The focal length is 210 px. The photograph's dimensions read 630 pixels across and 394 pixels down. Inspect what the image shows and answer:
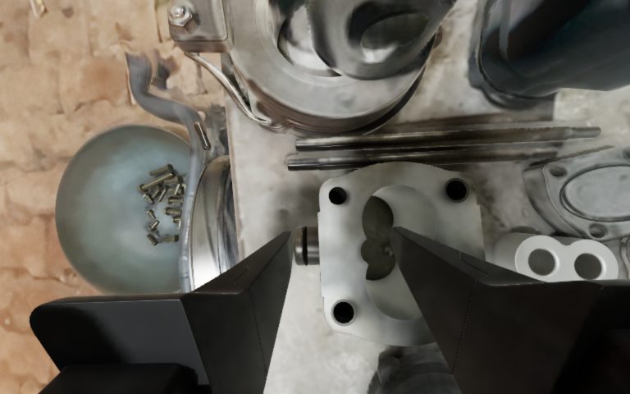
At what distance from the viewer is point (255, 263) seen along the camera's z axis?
0.232 feet

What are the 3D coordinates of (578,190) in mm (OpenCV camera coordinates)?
(210, -5, 165)

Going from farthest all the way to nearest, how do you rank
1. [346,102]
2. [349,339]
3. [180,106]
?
1. [180,106]
2. [349,339]
3. [346,102]

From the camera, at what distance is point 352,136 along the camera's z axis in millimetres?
184

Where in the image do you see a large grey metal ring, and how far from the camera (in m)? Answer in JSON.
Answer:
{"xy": [370, 105], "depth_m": 0.159}

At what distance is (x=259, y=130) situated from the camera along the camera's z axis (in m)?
0.195

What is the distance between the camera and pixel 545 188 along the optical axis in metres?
0.168

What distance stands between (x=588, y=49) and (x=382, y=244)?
0.177 m

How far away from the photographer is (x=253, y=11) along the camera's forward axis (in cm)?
16.1

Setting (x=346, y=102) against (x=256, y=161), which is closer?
(x=346, y=102)

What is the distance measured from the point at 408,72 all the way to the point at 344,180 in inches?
4.23

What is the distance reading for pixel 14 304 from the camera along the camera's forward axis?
24.24 inches

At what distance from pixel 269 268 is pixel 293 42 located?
21.8 cm

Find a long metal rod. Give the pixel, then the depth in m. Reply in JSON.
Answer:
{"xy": [437, 156], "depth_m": 0.178}

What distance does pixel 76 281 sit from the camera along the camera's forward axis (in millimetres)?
590

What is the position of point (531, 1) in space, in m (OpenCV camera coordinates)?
(0.149, -0.135, 0.143)

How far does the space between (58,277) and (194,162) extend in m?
0.613

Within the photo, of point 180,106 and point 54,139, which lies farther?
point 54,139

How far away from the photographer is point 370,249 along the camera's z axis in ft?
0.613
